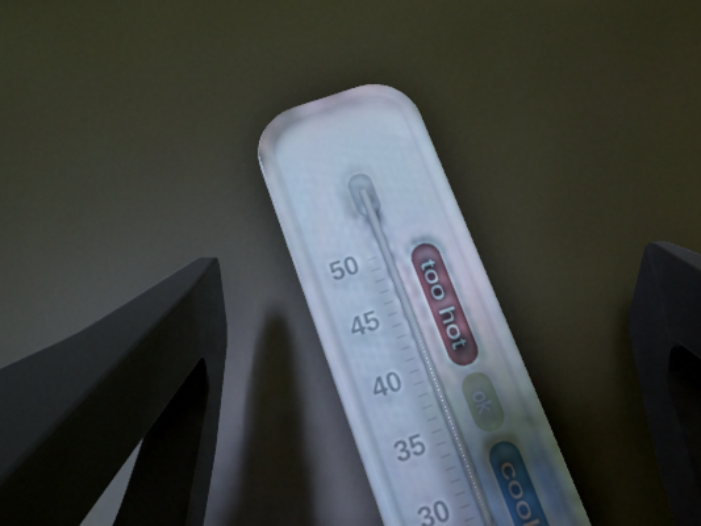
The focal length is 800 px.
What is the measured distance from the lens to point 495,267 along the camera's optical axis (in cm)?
14.1

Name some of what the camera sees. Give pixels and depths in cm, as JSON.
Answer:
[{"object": "white thermometer", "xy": [330, 172], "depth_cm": 13.7}]

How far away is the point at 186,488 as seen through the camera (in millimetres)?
94

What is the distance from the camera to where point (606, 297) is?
139 millimetres

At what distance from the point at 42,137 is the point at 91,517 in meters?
0.070

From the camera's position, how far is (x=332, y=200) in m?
0.135

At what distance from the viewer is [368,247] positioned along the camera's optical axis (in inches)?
5.23

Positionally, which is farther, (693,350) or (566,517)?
(566,517)

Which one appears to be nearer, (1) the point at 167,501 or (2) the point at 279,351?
(1) the point at 167,501

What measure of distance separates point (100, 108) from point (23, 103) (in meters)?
0.015

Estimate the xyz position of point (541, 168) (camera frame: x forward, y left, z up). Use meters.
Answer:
(0.146, -0.035, 0.017)

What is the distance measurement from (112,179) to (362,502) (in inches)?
2.88

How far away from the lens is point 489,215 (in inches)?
5.67

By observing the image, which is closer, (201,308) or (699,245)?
(201,308)

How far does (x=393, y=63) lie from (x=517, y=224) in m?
0.039

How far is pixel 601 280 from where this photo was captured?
140mm

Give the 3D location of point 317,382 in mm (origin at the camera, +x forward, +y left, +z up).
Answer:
(136, 6, -20)

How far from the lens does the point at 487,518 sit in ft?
0.394
